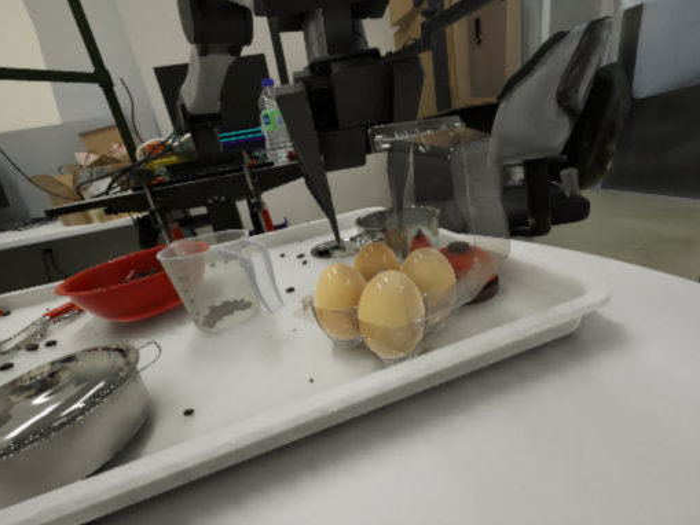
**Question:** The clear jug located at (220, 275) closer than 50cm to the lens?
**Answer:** yes

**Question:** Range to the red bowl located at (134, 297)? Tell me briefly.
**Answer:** Roughly 32.3cm from the viewpoint.

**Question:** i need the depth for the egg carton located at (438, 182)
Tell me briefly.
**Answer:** About 14.0cm from the camera.

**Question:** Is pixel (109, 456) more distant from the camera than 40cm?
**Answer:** no

